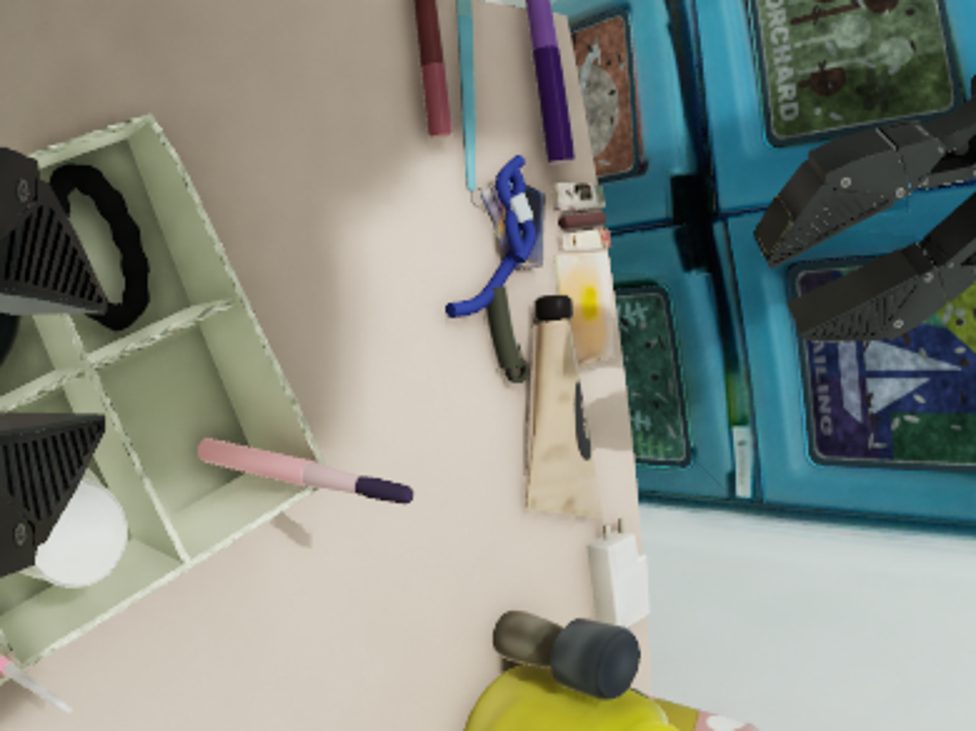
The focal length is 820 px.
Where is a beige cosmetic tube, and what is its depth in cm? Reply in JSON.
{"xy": [546, 489], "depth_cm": 49.7}
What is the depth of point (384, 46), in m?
0.433
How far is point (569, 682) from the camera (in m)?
0.426
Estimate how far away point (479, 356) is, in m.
0.475
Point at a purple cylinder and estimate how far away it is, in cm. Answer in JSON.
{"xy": [554, 91], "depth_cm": 49.5}
